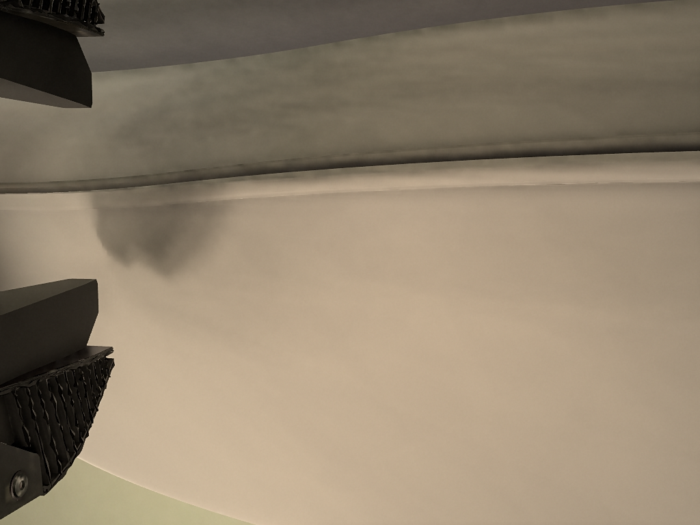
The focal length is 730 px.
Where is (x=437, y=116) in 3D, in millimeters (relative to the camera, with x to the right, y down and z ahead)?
(17, -29, 142)

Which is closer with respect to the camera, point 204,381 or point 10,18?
point 10,18

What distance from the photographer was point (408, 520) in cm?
20.9

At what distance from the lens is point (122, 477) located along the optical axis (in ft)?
0.988

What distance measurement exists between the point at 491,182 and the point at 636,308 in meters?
0.033

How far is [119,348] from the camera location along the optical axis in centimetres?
22.9

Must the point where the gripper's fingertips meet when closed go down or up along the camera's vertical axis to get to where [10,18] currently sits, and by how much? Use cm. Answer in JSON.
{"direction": "up", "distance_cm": 2.9}

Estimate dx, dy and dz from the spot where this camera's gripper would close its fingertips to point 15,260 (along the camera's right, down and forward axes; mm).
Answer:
(-34, 18, 31)

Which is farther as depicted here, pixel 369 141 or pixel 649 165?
pixel 369 141

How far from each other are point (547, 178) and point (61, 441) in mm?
115

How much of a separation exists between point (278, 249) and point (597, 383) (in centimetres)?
7.3

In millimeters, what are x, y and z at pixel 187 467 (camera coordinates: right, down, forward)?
(-58, 74, 260)

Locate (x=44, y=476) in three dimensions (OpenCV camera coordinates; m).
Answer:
(-0.064, 0.045, 0.152)

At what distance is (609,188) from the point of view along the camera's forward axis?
121mm

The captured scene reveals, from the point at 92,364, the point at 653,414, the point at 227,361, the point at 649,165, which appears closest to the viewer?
the point at 649,165

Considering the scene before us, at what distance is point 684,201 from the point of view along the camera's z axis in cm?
11.6

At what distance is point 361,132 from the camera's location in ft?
0.493

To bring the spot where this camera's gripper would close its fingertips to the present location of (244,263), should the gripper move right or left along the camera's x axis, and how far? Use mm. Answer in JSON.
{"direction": "right", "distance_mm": 45}

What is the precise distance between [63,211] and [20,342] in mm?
60

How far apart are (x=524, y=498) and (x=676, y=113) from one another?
10.0 centimetres

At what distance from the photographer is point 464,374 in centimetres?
15.9

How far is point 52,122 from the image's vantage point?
22.2cm

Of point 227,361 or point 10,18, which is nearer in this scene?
point 10,18

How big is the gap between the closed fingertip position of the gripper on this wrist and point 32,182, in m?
0.023

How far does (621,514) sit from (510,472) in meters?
0.025

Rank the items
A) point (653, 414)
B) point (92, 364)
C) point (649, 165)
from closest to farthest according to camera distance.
point (649, 165) < point (653, 414) < point (92, 364)

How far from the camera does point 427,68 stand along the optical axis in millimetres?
155
